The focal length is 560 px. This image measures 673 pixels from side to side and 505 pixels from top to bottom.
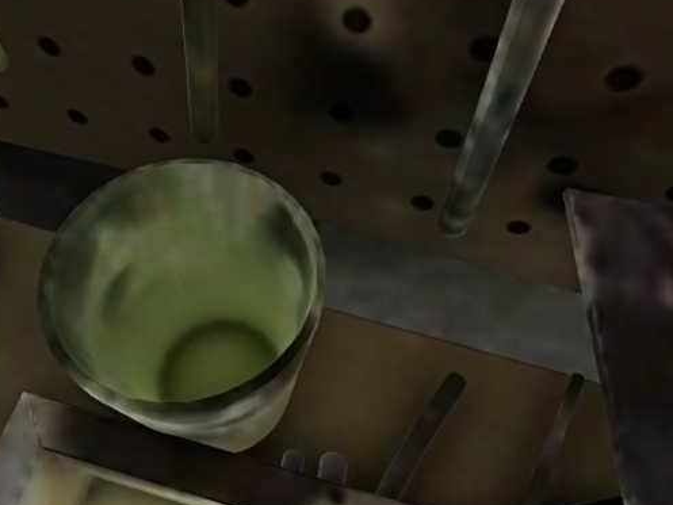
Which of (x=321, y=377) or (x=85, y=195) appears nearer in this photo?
(x=321, y=377)

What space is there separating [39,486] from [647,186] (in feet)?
0.430

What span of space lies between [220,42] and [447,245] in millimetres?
85

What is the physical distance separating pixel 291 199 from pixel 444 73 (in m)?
0.050

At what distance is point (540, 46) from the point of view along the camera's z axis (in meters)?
0.062

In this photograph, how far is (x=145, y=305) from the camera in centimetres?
10.5

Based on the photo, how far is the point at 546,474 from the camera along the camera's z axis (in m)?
0.106

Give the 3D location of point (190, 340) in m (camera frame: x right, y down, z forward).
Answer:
(-0.033, 0.020, 0.125)

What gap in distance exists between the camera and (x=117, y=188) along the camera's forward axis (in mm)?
81

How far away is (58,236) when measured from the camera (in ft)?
0.247

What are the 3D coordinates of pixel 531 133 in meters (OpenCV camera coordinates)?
(0.041, -0.026, 0.121)

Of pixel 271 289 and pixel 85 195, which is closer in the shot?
pixel 271 289

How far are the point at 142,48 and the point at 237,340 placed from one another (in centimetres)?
7.2

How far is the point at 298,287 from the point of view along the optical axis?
0.302ft

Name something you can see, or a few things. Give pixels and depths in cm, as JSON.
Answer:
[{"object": "small cloudy cup", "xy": [198, 259], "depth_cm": 10.6}]

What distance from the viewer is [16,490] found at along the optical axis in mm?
80

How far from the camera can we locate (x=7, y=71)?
14.3cm

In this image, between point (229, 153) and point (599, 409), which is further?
point (229, 153)
